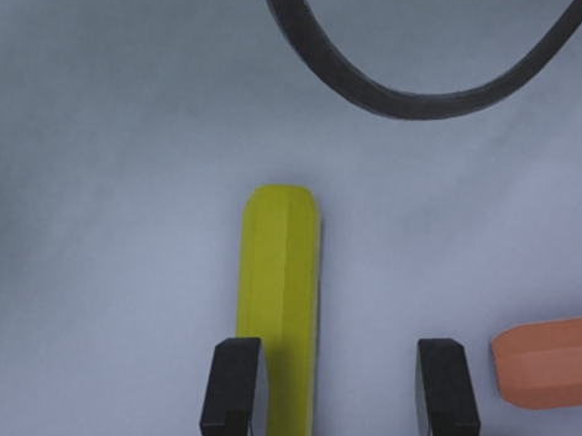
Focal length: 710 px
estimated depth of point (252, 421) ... 0.119 meters.
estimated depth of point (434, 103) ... 0.079 meters.
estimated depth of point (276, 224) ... 0.169 meters.
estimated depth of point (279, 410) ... 0.166 meters.
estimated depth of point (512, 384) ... 0.154 meters.
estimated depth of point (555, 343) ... 0.152 meters.
